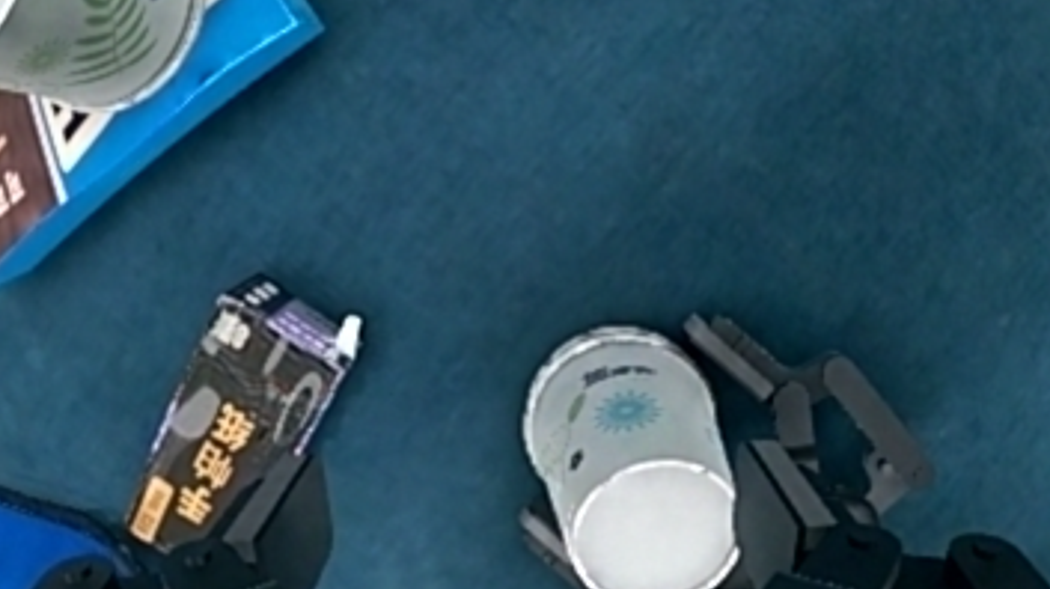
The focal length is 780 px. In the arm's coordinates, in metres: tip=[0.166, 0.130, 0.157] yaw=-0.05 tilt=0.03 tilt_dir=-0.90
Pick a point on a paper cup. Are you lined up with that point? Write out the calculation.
Paper cup: pixel (652, 435)
Spot straight below the gripper: (523, 313)
Gap right in the image ≈ 0.035 m
Gap up in the image ≈ -0.015 m
Image right, in the arm's axes = (cos(yaw), sin(yaw)) = (cos(-0.05), sin(-0.05)) = (0.999, -0.050)
Image up, in the arm's axes = (-sin(yaw), cos(yaw)) = (0.050, 0.999)
Move = gap right × image right + gap up × image up = 0.035 × (0.999, -0.050) + (-0.015) × (0.050, 0.999) = (0.034, -0.017) m
New position = tip + move = (0.166, 0.130) + (0.034, -0.017) = (0.200, 0.113) m
Length of the move = √(0.034² + (-0.017)²) = 0.038 m
Lined up (within 0.02 m)? 0.038 ≥ 0.02, so no
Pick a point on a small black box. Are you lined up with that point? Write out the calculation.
Small black box: pixel (257, 400)
Spot straight below the gripper: (523, 313)
Gap right in the image ≈ -0.092 m
Gap up in the image ≈ -0.018 m
Image right, in the arm's axes = (cos(yaw), sin(yaw)) = (cos(-0.05), sin(-0.05)) = (0.999, -0.050)
Image up, in the arm's axes = (-sin(yaw), cos(yaw)) = (0.050, 0.999)
Move = gap right × image right + gap up × image up = -0.092 × (0.999, -0.050) + (-0.018) × (0.050, 0.999) = (-0.093, -0.013) m
New position = tip + move = (0.166, 0.130) + (-0.093, -0.013) = (0.073, 0.117) m
Length of the move = √((-0.093)² + (-0.013)²) = 0.094 m
Lined up (within 0.02 m)? 0.094 ≥ 0.02, so no
